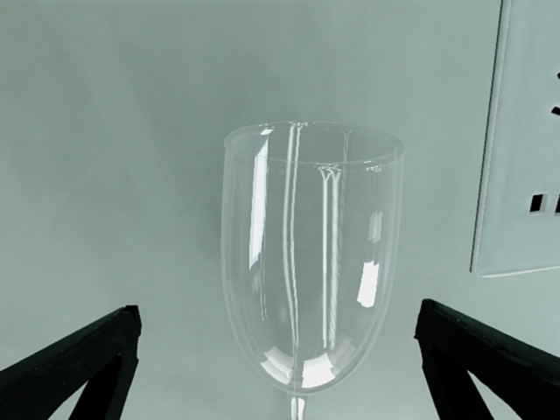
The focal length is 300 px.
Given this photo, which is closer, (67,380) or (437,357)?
(67,380)

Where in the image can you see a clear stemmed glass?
(297, 282)

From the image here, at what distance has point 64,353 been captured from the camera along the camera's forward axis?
0.064 m

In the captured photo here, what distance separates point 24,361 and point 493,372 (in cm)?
9.7

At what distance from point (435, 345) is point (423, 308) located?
1.0cm

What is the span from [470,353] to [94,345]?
89 millimetres

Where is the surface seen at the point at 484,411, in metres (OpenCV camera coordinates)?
(0.052, 0.051, 0.075)

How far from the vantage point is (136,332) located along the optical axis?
0.093 m

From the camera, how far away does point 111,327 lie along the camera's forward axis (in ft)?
0.257

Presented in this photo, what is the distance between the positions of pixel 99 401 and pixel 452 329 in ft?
0.306

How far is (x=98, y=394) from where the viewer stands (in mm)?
78

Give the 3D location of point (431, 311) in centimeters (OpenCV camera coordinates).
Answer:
(4.4, 2.9, 8.5)

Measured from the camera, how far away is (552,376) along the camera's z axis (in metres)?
0.052

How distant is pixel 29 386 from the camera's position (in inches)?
2.07

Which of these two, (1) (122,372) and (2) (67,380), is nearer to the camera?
(2) (67,380)

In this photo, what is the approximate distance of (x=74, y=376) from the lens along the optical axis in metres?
0.064

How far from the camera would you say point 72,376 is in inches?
2.50

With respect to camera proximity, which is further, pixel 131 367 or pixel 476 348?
pixel 131 367
